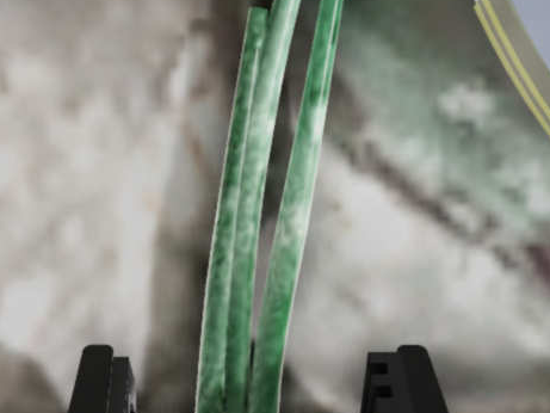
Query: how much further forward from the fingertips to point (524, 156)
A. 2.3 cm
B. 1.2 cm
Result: A
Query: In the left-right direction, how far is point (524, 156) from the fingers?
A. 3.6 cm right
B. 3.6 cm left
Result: A
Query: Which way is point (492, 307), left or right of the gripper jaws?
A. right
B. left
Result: A
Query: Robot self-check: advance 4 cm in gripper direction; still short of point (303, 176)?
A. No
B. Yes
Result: A
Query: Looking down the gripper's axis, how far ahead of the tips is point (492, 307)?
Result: 1.4 cm
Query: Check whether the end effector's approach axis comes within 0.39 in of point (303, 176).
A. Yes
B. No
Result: B
